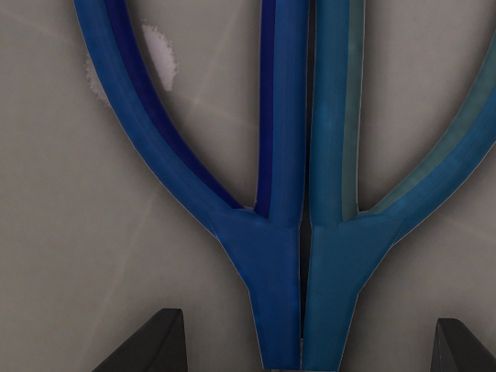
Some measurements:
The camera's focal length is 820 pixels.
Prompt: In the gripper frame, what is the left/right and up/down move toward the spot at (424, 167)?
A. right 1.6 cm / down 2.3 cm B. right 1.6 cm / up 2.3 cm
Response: B

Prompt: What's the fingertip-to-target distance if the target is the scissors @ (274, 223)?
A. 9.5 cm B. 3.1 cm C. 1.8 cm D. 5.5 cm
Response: C

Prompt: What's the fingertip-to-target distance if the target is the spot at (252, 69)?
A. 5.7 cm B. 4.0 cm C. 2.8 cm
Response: B

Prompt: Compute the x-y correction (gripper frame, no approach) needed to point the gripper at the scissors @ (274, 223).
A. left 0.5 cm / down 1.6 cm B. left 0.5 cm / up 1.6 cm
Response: B

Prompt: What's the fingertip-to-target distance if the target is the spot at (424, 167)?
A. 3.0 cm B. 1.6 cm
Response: A

